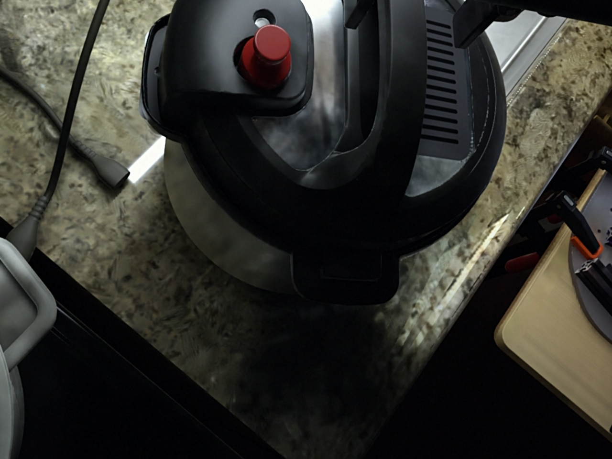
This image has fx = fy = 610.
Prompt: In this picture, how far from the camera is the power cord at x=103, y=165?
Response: Approx. 54.1 centimetres

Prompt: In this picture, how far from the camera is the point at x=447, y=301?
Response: Approx. 61.3 centimetres

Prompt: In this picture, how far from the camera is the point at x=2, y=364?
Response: Approx. 33.6 centimetres

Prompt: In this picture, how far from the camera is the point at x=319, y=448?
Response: Approx. 54.6 centimetres

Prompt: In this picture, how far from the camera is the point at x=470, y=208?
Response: Approx. 42.4 centimetres

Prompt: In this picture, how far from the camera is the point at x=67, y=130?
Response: Approx. 50.2 centimetres

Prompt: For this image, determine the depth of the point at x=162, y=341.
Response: Approx. 53.4 centimetres

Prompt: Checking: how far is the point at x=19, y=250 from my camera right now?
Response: Approx. 50.4 centimetres

